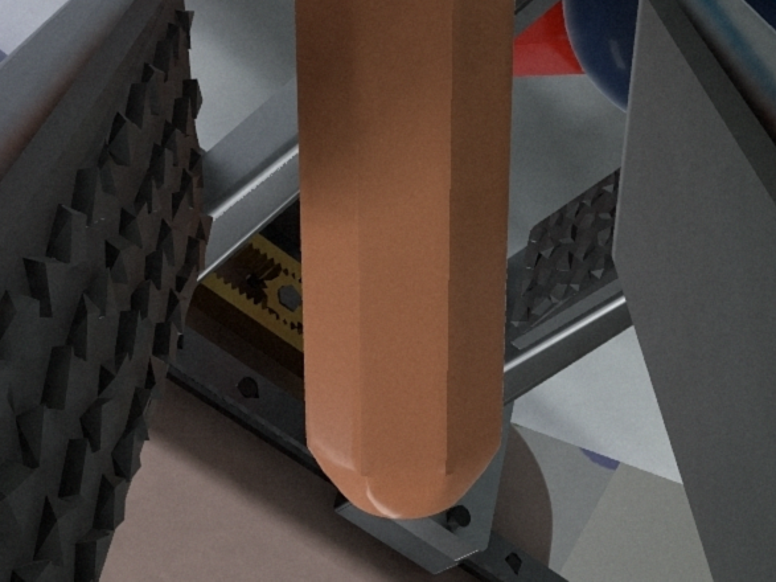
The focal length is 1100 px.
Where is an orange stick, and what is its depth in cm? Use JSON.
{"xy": [402, 40], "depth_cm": 8.1}
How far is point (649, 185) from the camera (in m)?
0.081
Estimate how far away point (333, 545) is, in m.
0.181
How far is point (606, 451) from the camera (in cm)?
49.0
